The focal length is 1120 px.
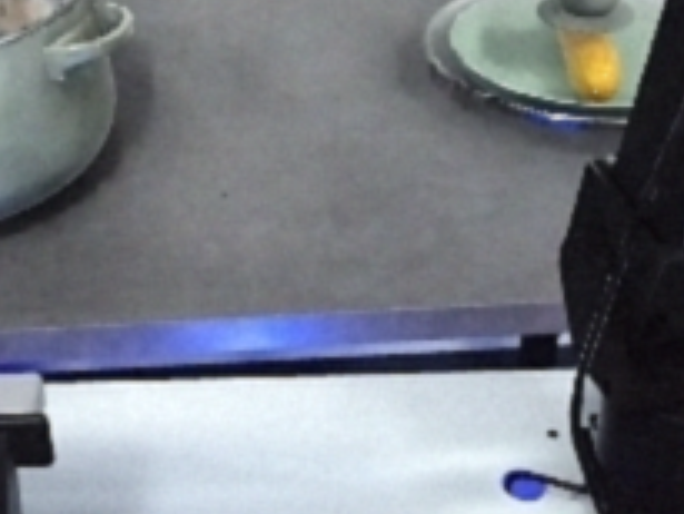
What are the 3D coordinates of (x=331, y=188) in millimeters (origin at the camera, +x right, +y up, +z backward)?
(-9, 46, -744)

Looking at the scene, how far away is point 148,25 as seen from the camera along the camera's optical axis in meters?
0.938

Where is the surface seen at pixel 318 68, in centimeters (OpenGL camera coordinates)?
(-2.0, 14.9, -87.6)

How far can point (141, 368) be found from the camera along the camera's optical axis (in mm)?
1691

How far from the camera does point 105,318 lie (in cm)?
63.7

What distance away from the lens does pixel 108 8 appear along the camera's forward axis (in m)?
0.694

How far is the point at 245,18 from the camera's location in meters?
0.948

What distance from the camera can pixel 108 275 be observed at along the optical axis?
26.31 inches

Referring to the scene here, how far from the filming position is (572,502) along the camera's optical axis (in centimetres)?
53.7

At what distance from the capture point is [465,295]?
0.661 metres

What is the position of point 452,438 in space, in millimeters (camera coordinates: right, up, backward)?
(50, -86, -566)

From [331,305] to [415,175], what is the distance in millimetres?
145

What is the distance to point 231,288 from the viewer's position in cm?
66.1
